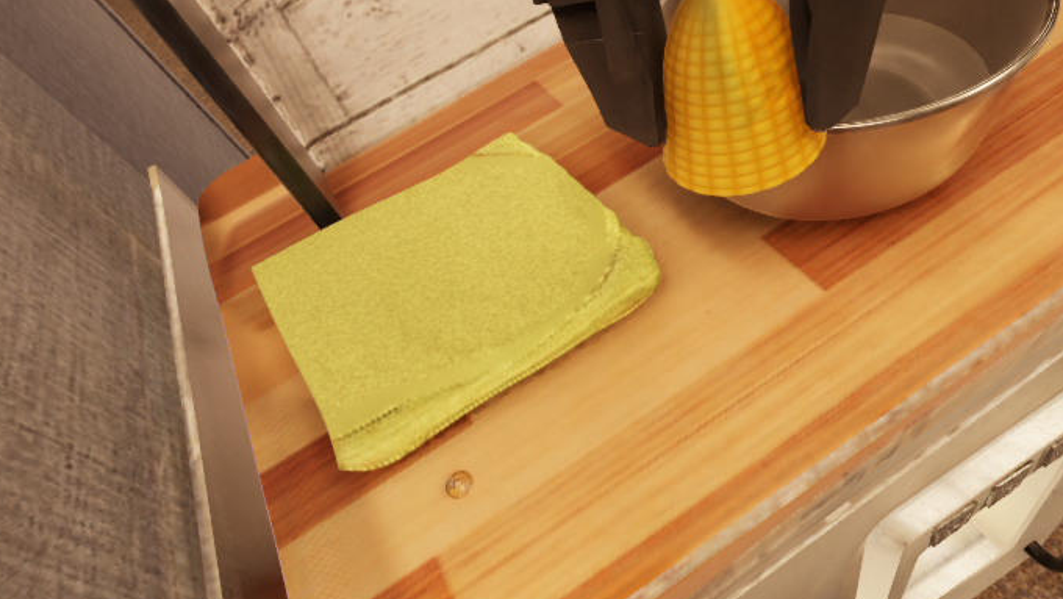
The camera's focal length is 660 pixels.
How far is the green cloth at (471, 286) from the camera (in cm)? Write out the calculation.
Real size ≈ 11.4 cm
Opposite edges: (301, 375), (614, 212)
Size in pixels = sqrt((614 - 301)^2 + (375 - 212)^2) = 353 px
Depth = focal length * real size / size in pixels = 660 * 11.4 / 353 = 21.3 cm
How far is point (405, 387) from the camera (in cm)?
19.9
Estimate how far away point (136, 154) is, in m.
0.410
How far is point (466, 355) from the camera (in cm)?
20.0
